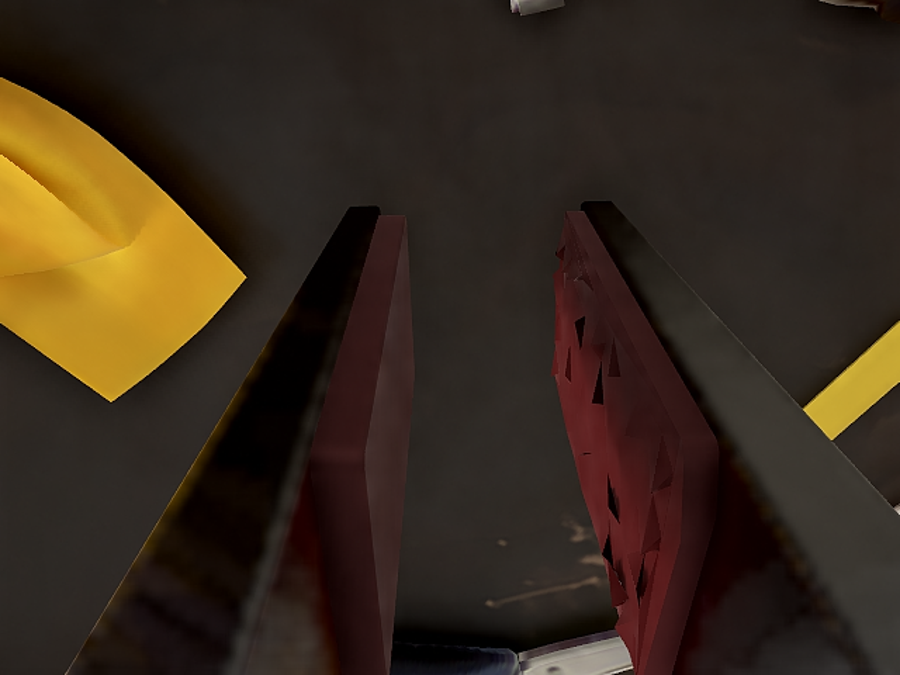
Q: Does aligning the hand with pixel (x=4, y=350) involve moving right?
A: no
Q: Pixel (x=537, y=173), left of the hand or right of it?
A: right
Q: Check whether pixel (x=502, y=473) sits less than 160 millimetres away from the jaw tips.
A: yes
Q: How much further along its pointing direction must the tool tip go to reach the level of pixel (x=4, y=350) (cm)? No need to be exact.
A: 4 centimetres
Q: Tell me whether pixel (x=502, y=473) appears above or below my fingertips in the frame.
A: below
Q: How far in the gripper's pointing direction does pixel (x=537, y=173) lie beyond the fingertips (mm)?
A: 39 millimetres
